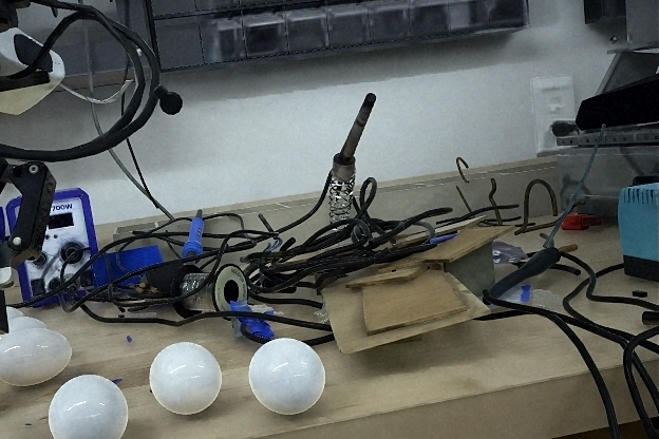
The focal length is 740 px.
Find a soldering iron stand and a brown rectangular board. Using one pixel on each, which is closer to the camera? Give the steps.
Soldering iron stand: at (344, 170), depth: about 88.2 cm
Brown rectangular board: at (410, 298), depth: about 55.1 cm
Comparison: 55.1 < 88.2
Closer to the camera: brown rectangular board
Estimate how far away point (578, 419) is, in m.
0.46
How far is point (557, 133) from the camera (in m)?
1.23
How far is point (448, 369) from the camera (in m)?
0.49
